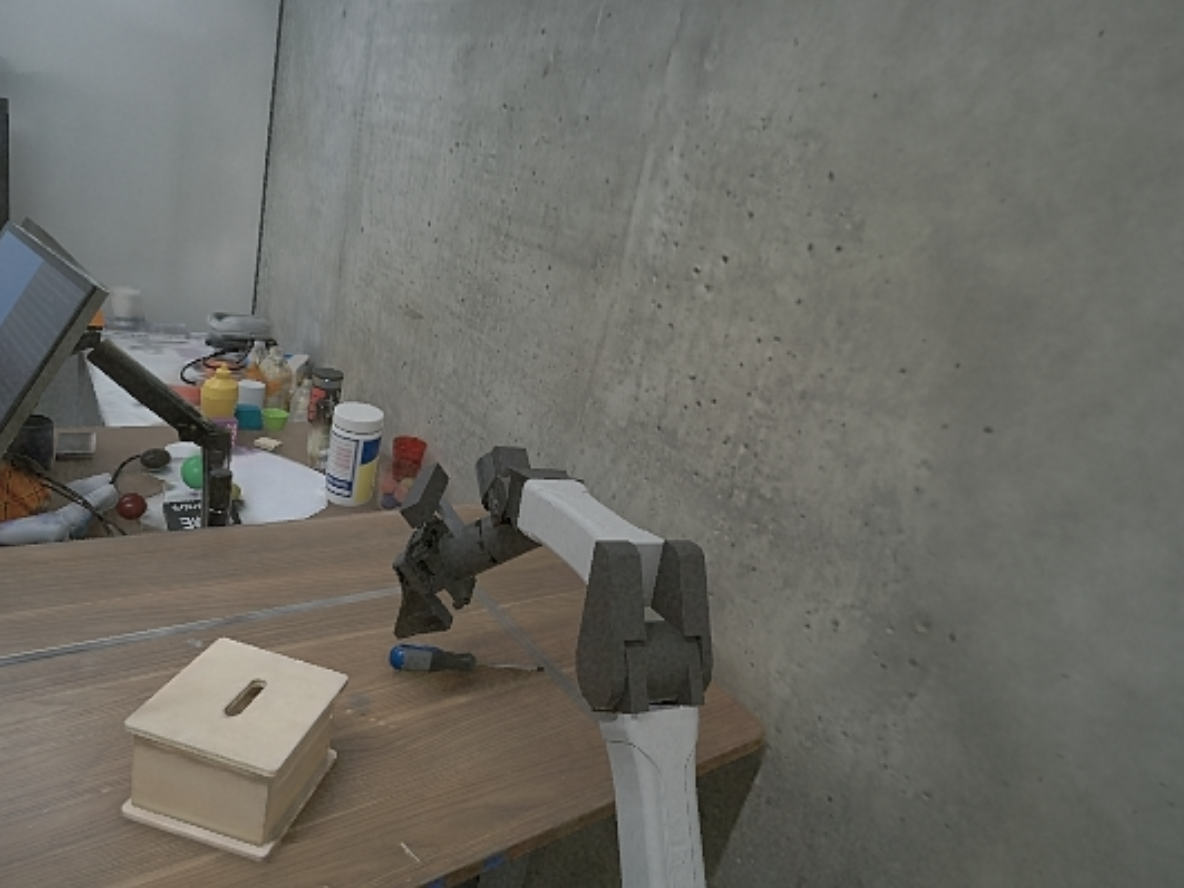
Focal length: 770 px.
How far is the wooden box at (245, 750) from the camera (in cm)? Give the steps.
Physical span ≈ 20.9 cm
Opposite edges: (131, 714), (325, 775)
Span in pixels = √((325 − 131)² + (775 − 714)²) = 203 px
Depth = focal length × physical span / span in pixels = 770 × 20.9 / 203 = 79.3 cm
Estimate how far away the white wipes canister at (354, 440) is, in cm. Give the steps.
Physical span ≈ 22.6 cm
Opposite edges: (348, 505), (359, 403)
Span in pixels = √((359 − 348)² + (505 − 403)²) = 103 px
Depth = focal length × physical span / span in pixels = 770 × 22.6 / 103 = 169.0 cm
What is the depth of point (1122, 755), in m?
0.76
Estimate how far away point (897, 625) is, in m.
0.94
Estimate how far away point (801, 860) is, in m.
1.06
